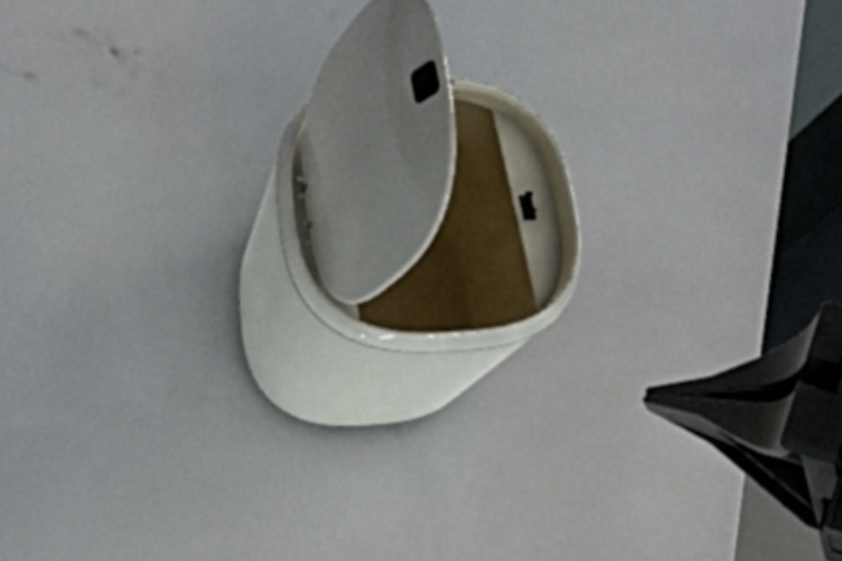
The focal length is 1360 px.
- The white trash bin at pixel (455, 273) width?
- 18.6 cm
